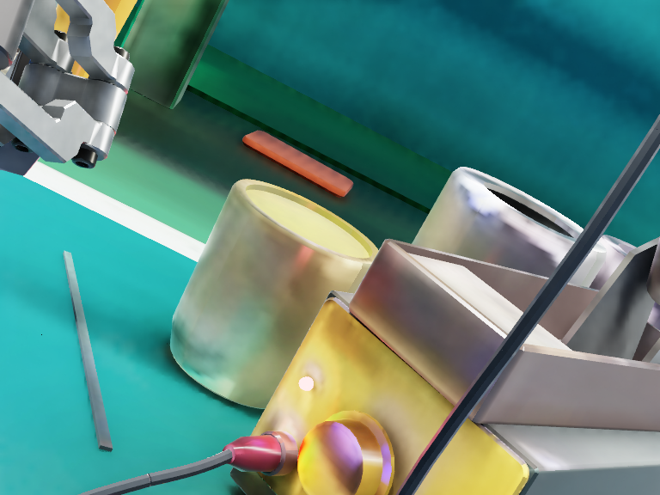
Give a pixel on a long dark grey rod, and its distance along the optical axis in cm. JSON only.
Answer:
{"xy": [595, 222], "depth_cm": 28.1}

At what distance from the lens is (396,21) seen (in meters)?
1.514

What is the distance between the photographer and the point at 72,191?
674 millimetres

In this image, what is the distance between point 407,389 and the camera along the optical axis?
0.384m

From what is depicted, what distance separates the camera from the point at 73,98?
23.7 centimetres

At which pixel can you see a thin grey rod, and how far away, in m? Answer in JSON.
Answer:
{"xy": [79, 314], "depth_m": 0.513}

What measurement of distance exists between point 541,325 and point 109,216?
0.294 metres

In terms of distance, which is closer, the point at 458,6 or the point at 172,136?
the point at 172,136

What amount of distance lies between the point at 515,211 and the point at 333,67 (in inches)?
40.82

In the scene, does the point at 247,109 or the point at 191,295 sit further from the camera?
the point at 247,109

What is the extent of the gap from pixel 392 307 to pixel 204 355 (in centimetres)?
14.5

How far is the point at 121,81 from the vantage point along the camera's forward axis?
0.783 feet

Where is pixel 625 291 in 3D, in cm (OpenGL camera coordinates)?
(12.4, -1.9, -45.6)

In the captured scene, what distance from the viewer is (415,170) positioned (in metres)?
1.416

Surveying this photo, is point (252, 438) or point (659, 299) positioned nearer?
point (252, 438)

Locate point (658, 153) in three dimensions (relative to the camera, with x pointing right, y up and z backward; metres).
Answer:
(0.476, 0.136, -1.566)

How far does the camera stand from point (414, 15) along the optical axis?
1.511m

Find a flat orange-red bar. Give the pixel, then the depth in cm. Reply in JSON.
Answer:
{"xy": [301, 165], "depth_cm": 106.8}

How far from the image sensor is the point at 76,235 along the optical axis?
610 millimetres

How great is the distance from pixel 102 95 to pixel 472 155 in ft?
4.455
